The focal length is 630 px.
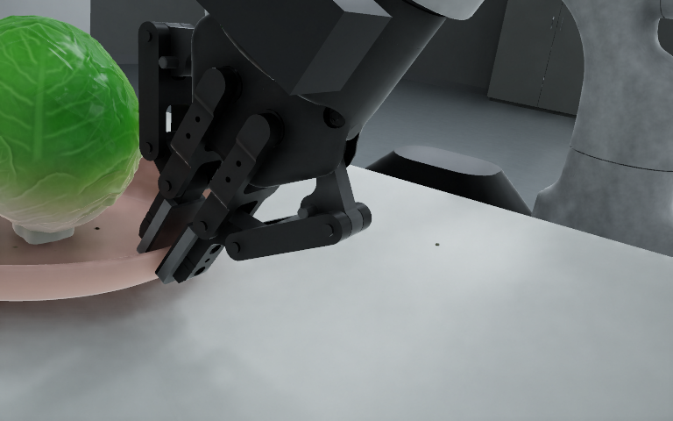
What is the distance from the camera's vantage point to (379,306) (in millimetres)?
338

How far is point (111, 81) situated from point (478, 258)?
25.5cm

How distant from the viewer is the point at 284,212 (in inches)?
18.02

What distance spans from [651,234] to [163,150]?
519mm

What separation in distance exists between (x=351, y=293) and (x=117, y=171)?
13.9 centimetres

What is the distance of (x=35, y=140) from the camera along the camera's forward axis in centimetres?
28.6

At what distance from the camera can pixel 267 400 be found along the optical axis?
0.247 meters

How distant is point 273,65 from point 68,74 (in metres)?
0.180

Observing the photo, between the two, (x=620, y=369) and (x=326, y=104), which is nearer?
(x=326, y=104)

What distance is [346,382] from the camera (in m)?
0.266

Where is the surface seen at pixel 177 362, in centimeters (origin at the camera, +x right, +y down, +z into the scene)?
(-6.6, 6.3, 26.3)

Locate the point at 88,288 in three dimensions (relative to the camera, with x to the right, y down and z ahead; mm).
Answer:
(-108, 34, 276)

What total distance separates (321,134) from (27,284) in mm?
138

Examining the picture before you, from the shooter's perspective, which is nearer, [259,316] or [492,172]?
[259,316]

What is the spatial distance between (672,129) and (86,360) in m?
0.549

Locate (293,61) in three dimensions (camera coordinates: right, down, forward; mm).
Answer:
(-11, -36, 154)

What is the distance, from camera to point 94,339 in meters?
0.270

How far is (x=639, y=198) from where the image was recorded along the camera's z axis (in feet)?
1.996

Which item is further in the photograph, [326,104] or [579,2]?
[579,2]

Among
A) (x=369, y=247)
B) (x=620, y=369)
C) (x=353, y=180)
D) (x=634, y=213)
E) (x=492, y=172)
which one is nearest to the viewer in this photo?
(x=620, y=369)

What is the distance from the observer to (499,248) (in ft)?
1.477

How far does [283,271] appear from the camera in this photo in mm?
362

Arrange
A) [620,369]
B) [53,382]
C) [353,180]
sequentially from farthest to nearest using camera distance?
[353,180]
[620,369]
[53,382]
